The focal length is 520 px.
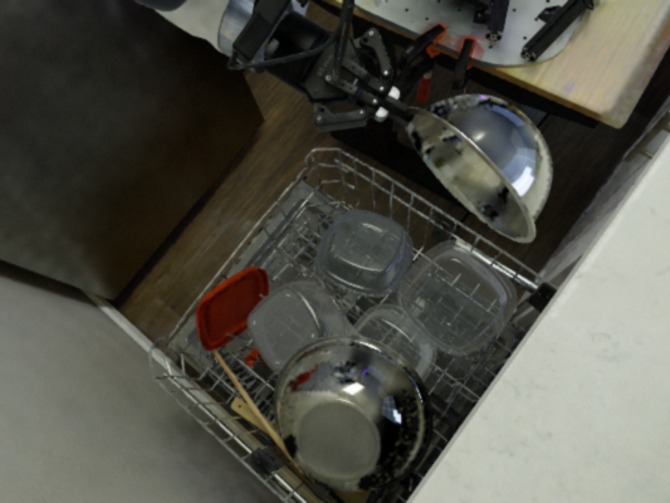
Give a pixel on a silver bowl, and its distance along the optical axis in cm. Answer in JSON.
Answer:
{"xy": [492, 142], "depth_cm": 49.9}

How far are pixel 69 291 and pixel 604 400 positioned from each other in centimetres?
138.9

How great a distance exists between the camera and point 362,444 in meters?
0.797

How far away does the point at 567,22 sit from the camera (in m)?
0.826

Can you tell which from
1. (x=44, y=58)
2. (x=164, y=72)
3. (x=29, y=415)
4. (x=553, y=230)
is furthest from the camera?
(x=553, y=230)

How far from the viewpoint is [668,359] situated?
0.572 metres

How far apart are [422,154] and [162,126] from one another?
0.859 m

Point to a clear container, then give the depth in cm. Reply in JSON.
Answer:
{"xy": [444, 297], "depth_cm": 84.7}

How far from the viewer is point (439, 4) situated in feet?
2.920

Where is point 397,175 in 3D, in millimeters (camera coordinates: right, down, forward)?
(201, -244, 1663)

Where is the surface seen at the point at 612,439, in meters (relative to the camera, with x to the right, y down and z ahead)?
(0.296, 0.200, 0.556)

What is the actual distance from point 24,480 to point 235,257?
42.52 inches

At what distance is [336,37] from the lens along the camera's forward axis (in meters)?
0.526

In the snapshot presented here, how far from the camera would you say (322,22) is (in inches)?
73.21

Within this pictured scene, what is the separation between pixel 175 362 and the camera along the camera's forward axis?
1.568 metres

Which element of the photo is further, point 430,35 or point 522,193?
point 430,35

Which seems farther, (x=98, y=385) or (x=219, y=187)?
(x=219, y=187)

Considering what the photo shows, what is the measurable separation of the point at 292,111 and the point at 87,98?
2.693 feet

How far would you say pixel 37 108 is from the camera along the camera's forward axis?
97.6cm
